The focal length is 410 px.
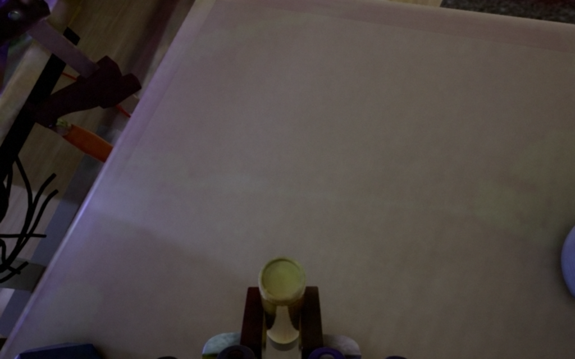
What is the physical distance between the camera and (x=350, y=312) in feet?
0.84

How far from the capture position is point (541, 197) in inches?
9.81

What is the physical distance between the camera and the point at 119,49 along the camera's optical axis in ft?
5.08

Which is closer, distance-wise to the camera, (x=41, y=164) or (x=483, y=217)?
(x=483, y=217)

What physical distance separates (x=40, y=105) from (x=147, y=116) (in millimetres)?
147

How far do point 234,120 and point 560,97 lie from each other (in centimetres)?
22.7

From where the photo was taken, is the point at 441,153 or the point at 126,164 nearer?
the point at 441,153

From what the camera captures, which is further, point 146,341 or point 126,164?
point 126,164

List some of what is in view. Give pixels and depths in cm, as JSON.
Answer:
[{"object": "yellow cylinder", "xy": [282, 290], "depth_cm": 13.6}]

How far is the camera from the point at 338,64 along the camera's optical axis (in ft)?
1.06

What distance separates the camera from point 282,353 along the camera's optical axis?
26.0 cm

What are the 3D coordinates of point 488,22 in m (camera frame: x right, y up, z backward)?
(0.145, 0.114, -0.299)

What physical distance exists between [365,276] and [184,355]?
132 mm

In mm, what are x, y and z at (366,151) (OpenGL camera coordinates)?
(56, 20, -291)

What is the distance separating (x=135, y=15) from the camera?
158.9 cm

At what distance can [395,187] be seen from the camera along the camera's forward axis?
0.907 feet

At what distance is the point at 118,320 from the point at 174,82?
20.0cm

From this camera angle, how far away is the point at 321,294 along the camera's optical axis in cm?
26.6
